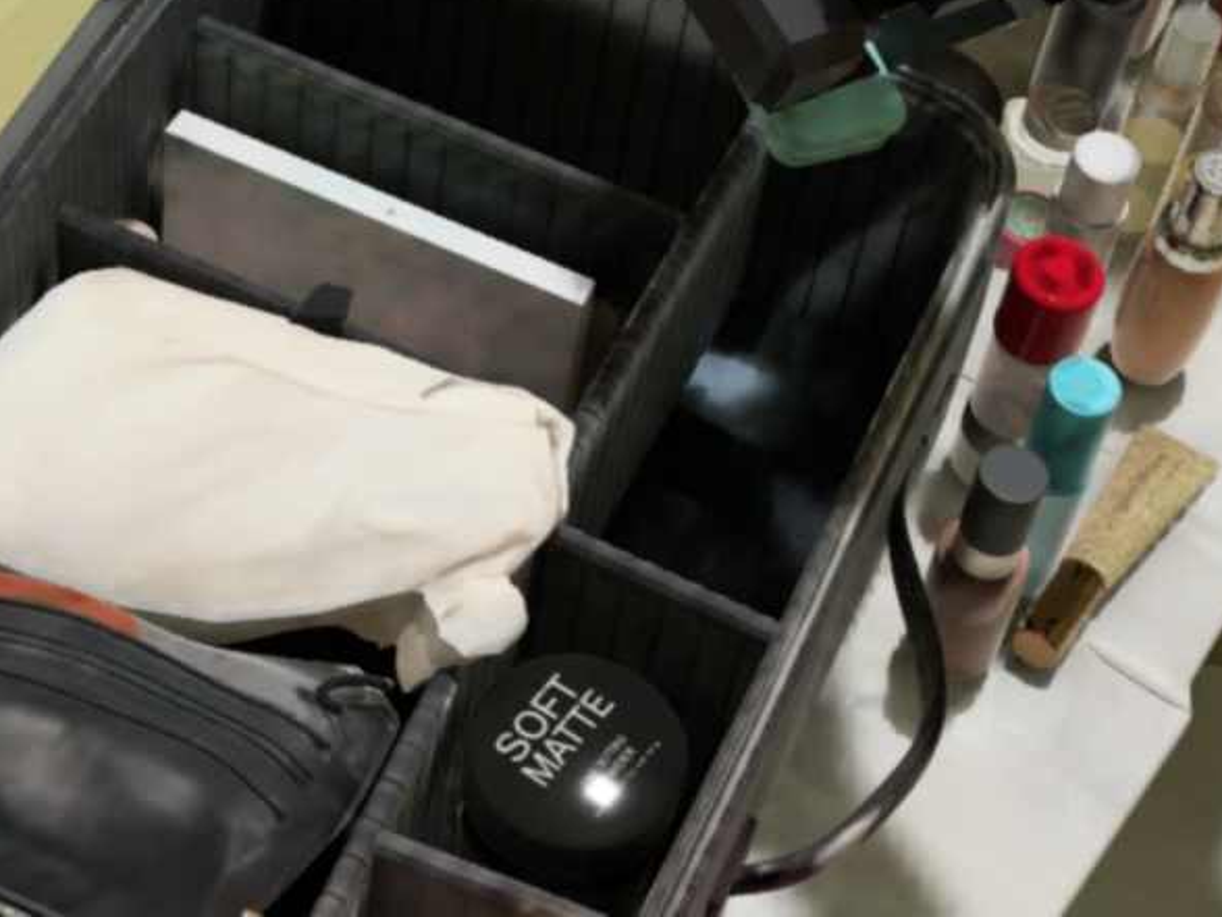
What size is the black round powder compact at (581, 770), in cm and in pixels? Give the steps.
True size ≈ 7.5 cm
Endpoints: (465, 732), (677, 802)
Size in the image = sqrt((677 - 465)^2 + (802 - 732)^2) = 223 px
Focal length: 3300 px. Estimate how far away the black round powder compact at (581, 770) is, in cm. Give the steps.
Distance = focal length * true size / size in the image = 3300 * 7.5 / 223 = 111.0 cm
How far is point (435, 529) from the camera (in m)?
1.137
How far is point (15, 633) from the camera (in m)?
1.082
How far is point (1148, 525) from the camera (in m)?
1.343
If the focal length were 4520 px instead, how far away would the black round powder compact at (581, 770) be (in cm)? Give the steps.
Distance = focal length * true size / size in the image = 4520 * 7.5 / 223 = 152.0 cm
